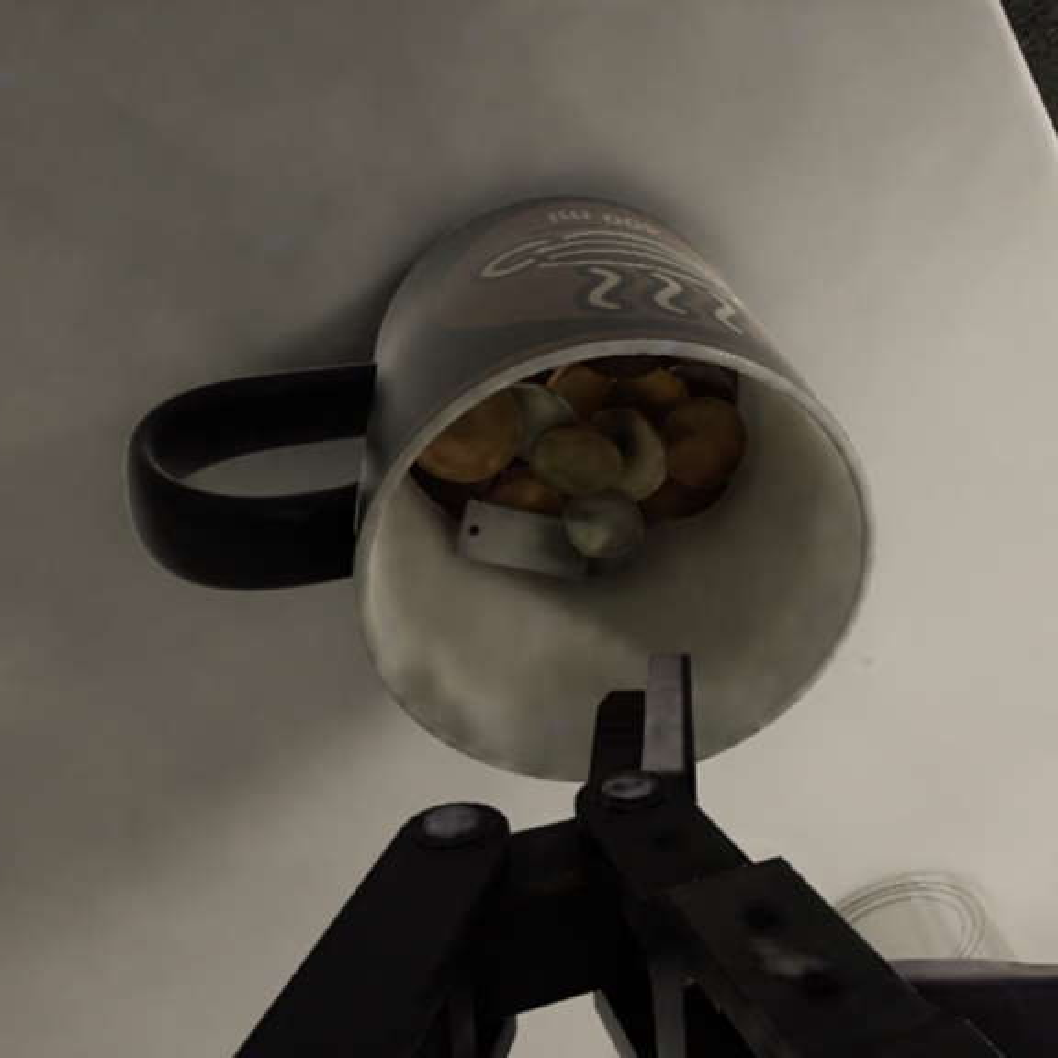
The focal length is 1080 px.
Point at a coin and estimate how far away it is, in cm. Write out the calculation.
Pixel: (636, 452)
Endpoints: (621, 407), (643, 497)
Apparent size = sqrt((643 - 621)^2 + (497 - 407)^2) = 93 px
Physical size ≈ 2.1 cm
Depth = focal length * physical size / apparent size = 1080 * 2.1 / 93 = 24.4 cm
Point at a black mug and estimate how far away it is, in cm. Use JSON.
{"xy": [807, 572], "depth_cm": 21.2}
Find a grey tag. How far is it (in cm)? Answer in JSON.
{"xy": [550, 546], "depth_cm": 24.8}
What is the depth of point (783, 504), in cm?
22.6
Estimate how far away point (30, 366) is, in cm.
23.5
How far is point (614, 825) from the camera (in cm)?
11.0
